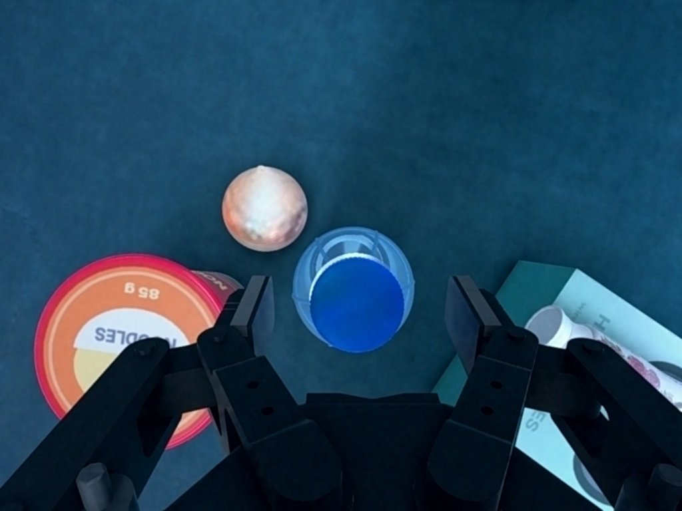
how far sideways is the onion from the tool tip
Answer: Left: 2.7 inches
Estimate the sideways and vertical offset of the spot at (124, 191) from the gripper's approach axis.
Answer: Left: 7.4 inches; down: 0.4 inches
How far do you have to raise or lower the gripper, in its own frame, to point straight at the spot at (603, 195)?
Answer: Down: 0.6 inches
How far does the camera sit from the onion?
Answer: ~11.5 inches
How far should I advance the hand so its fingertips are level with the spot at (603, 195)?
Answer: ~7.9 inches
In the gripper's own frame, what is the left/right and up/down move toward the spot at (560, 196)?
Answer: Right: 6.9 inches; down: 0.6 inches
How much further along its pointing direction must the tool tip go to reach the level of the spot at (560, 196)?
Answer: ~7.9 inches
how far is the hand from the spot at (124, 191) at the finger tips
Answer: ~10.9 inches
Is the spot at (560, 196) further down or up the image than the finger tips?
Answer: Up
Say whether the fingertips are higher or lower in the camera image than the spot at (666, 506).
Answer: Higher
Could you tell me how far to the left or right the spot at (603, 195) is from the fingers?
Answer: Right: 8.3 inches
